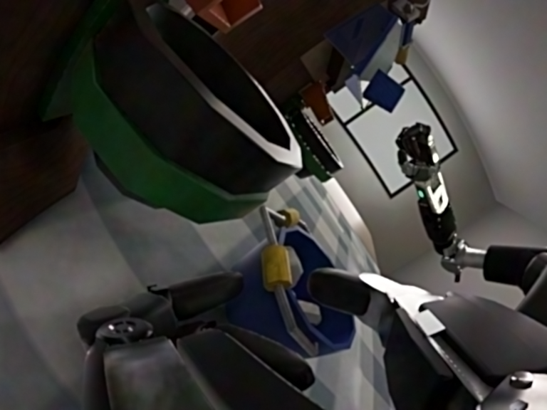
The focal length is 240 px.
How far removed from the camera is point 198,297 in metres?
0.078

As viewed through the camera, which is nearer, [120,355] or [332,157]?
[120,355]

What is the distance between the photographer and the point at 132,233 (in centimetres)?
10.3

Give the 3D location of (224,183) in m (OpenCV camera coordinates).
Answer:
(-0.009, -0.004, 0.046)

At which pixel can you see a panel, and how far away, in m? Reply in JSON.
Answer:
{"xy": [374, 33], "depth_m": 0.128}

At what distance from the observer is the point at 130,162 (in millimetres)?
36

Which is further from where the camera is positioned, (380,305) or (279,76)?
(279,76)

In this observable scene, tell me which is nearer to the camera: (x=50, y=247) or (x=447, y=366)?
(x=447, y=366)

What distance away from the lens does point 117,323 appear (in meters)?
0.042

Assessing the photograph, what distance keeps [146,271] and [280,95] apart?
0.170m

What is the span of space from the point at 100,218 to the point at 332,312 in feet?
0.502

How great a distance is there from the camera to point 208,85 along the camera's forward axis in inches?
3.18

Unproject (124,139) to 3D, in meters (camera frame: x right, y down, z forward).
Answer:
(-0.025, -0.011, 0.035)

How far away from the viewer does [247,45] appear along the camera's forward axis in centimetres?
15.3

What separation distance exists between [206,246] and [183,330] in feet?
0.249

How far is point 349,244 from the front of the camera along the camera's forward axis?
459 mm

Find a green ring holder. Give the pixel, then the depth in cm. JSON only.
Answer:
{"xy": [117, 136], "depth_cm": 3.4}

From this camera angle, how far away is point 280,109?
0.212 meters

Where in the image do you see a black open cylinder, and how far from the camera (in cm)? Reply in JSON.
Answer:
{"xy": [159, 85], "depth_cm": 3.1}

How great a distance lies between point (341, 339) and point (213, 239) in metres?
0.101
